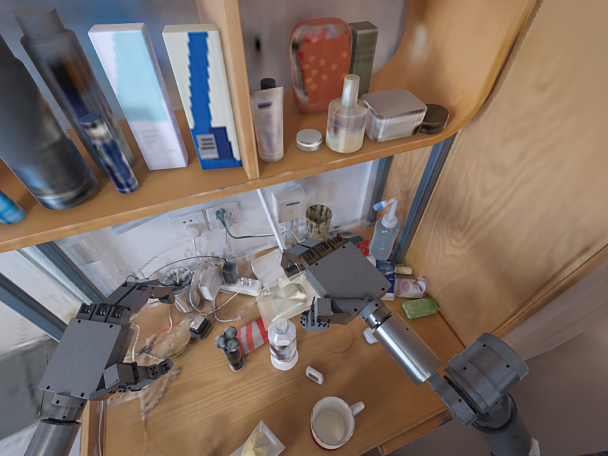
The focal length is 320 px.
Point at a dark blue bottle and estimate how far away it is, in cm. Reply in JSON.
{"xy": [117, 174], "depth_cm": 41.9}
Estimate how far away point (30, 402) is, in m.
0.822
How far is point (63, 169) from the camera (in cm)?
38.8
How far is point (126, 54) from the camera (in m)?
0.359
